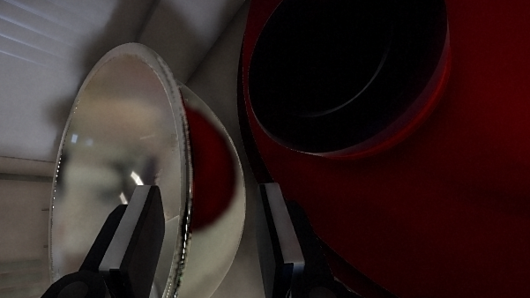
Can you confirm the jaws are lined up with the dark red lid to within 30 mm?
No.
Give me the side offset to the surface at 239,73, measured from the fingertips. (Unit: mm)
14 mm right.
What left-right and up-down translation of the end effector aligns it with the surface at 198,4, leaving depth alone? (Unit: mm)
14 mm left, then 62 mm up.
Which vertical adjustment, up or down in the camera picture, aims the jaws straight at the surface at 239,73?
Up.
Are the gripper fingertips closer than 90 mm to the surface at 212,88?
No.
How far does the camera sit from the dark red lid? (Unit: mm)
78 mm.
How far in front of the end effector tip, along its axis, is the surface at 198,4? (Unit: mm)
140 mm.
